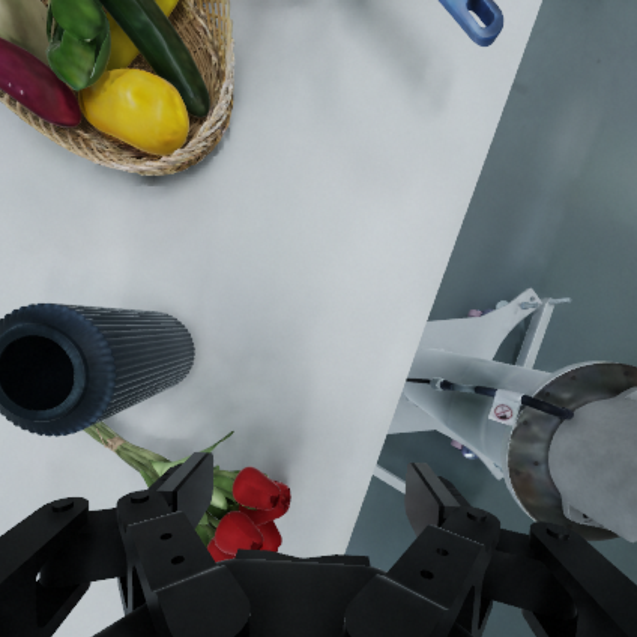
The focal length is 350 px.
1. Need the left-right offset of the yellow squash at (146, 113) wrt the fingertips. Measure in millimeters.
Left 159 millimeters.
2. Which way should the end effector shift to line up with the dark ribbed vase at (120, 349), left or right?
Left.
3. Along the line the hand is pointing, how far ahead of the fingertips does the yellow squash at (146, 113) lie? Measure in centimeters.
20.4 centimeters.
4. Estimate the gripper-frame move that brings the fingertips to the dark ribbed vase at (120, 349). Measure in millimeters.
Left 142 millimeters; up 46 millimeters; forward 110 millimeters.
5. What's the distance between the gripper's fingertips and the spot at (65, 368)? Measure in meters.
0.293 meters.
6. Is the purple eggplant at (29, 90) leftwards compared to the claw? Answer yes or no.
Yes.
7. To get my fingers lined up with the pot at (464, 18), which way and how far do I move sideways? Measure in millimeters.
Right 129 millimeters.
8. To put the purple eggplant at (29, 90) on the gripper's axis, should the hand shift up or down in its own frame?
Up.
